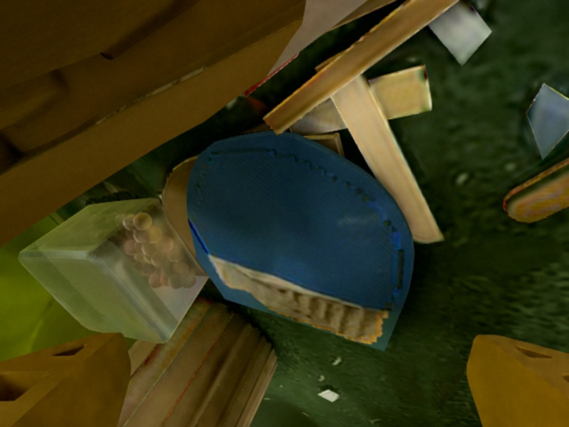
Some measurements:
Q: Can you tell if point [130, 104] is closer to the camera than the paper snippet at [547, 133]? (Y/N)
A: N
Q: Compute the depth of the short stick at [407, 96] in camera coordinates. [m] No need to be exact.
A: 0.08 m
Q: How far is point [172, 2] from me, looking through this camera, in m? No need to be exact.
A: 0.09 m
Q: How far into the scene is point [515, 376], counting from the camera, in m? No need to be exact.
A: 0.07 m
